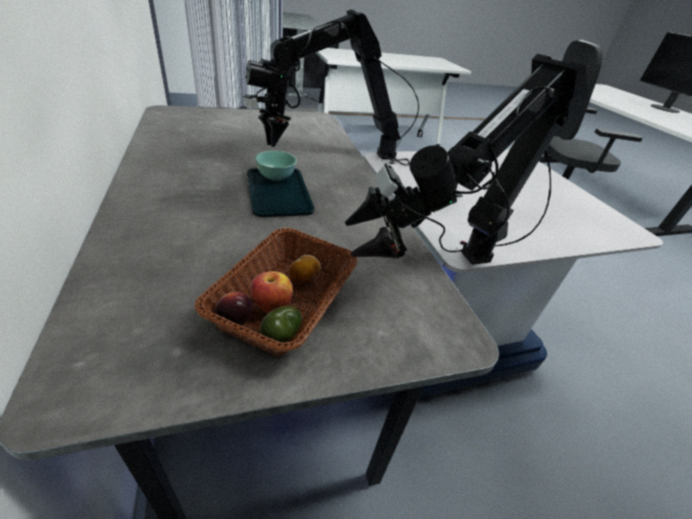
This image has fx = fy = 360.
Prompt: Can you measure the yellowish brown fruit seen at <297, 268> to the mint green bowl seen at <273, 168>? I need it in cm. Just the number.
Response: 43.9

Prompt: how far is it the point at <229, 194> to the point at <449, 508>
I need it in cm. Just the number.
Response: 117.1

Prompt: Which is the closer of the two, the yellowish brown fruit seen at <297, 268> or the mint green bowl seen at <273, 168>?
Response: yellowish brown fruit

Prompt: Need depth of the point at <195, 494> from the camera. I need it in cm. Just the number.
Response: 108.0

